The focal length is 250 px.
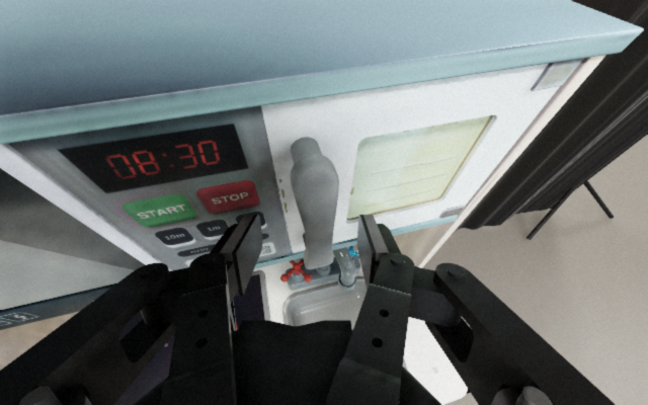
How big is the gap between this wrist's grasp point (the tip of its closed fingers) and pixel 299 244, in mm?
55

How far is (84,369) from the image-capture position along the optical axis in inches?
2.50

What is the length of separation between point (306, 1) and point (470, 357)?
6.42 inches

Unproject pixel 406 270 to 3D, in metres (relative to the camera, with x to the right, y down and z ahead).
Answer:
(0.029, 0.024, 0.089)

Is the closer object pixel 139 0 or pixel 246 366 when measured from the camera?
pixel 246 366

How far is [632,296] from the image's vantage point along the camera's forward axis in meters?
1.212

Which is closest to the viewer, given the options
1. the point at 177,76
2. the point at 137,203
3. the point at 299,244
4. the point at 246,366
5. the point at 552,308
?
the point at 246,366

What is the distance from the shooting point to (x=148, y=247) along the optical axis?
0.143 meters

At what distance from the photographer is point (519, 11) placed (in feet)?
0.384

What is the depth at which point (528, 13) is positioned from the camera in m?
0.115

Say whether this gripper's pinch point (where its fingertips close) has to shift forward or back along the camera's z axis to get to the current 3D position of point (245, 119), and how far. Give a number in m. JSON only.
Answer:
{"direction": "back", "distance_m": 0.040}

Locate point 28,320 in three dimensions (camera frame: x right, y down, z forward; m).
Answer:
(-0.202, 0.081, 0.173)

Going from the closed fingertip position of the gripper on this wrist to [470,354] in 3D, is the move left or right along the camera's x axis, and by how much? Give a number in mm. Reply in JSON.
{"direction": "right", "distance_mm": 51}

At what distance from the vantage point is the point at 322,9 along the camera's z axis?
0.119m

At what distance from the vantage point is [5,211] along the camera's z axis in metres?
0.143

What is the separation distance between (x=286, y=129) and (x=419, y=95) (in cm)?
5.8

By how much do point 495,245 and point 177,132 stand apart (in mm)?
1628

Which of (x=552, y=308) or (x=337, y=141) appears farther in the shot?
(x=552, y=308)

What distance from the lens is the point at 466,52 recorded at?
0.093m

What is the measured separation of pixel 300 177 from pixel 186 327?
58 mm

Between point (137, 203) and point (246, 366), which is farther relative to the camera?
point (137, 203)

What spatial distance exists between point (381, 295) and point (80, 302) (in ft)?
0.694

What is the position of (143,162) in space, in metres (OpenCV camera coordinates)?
(-0.071, -0.016, 0.099)

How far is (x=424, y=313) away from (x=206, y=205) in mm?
109

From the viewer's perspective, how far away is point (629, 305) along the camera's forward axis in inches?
46.74

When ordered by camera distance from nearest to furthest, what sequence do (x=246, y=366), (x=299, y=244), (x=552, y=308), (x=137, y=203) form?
(x=246, y=366) < (x=137, y=203) < (x=299, y=244) < (x=552, y=308)

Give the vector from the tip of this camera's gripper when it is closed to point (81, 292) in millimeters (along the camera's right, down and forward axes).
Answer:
(-149, 42, 28)
